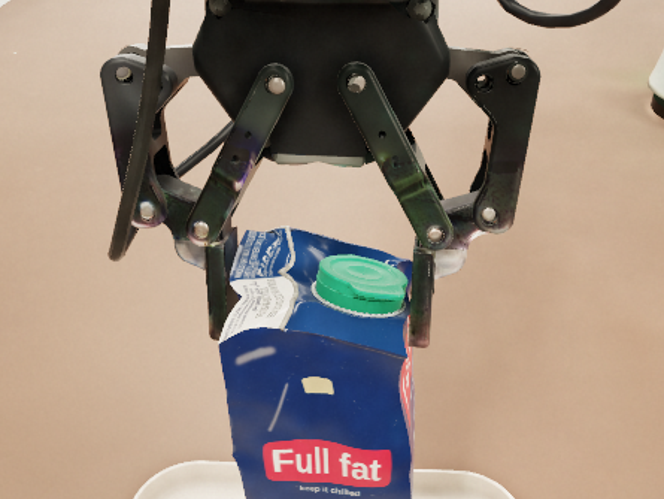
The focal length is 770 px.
the surface at x=221, y=84 camera range: 9.9 inches
depth difference (the surface at x=60, y=129 farther than the surface at x=609, y=268): 8.9 inches
deeper object, the surface at x=278, y=9 vs the surface at x=29, y=318: the surface at x=29, y=318
camera-to-surface at x=181, y=360 distance: 22.1 inches
the surface at x=300, y=284 z distance from camera: 10.8 inches
